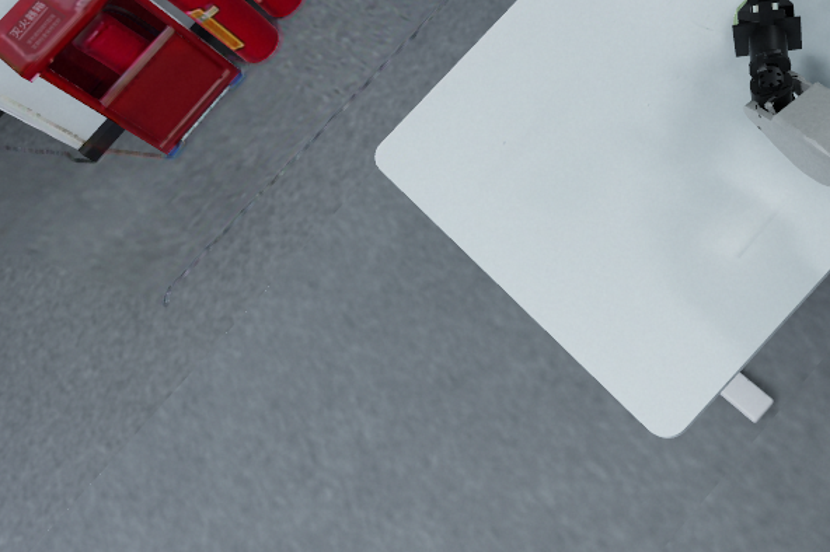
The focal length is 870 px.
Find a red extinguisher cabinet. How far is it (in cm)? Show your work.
Position in the image: (52, 28)
Edges: (77, 100), (156, 4)
Size in pixels = sqrt((156 - 77)**2 + (100 - 4)**2) = 124 px
Actual size ~ 34.8 cm
Depth = focal length * actual size / size in pixels = 870 * 34.8 / 124 = 244.2 cm
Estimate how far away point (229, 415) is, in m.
2.45
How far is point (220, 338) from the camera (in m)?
2.54
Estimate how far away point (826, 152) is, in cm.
118.4
